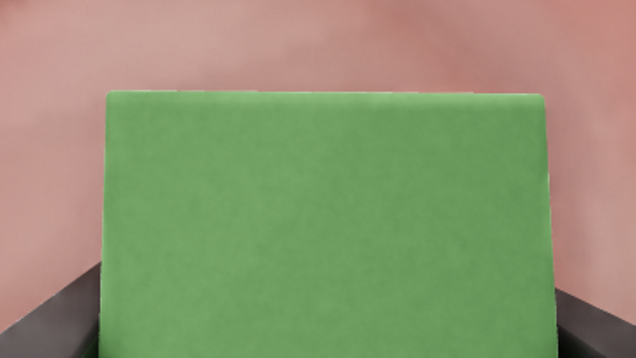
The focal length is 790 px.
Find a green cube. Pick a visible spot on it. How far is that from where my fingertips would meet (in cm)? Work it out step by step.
Where the fingertips would meet: at (286, 294), depth ≈ 11.3 cm
Green cube: at (386, 237), depth ≈ 8.6 cm
Forward = object depth − fingertip depth = 8.6 − 11.3 = -2.7 cm
Right of the fingertips ≈ 0.8 cm
Down from the fingertips ≈ -0.8 cm
Straight-line distance = √(forward² + right² + down²) = √((-2.7)² + 0.8² + (-0.8)²) = 2.9 cm
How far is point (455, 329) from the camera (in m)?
0.085
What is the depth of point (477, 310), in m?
0.085
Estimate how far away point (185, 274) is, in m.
0.086
